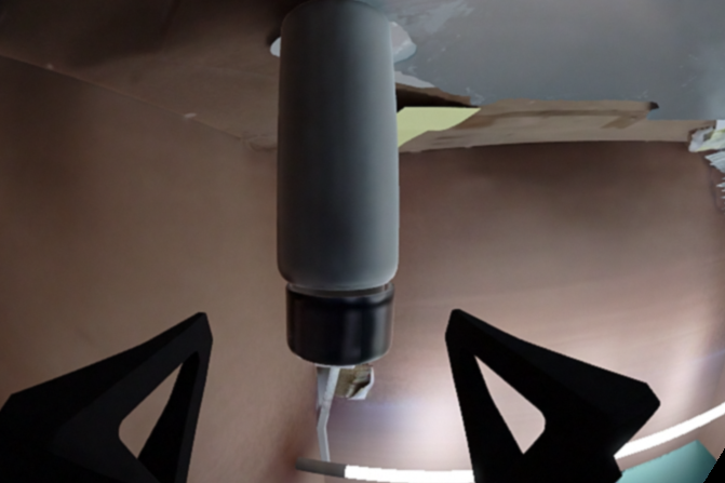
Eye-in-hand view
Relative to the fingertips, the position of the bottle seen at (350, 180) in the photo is higher.
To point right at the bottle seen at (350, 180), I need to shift 1.0 centimetres to the right and 4.0 centimetres up.
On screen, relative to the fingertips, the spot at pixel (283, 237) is higher.
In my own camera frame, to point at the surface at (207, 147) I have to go up.
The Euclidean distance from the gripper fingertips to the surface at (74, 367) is 20.7 centimetres.
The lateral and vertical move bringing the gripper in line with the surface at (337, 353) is 0.5 centimetres to the right and 3.6 centimetres down.
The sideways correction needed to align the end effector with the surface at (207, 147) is 13.6 centimetres to the left.
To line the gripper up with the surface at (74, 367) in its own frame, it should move 18.5 centimetres to the left and 9.0 centimetres down.
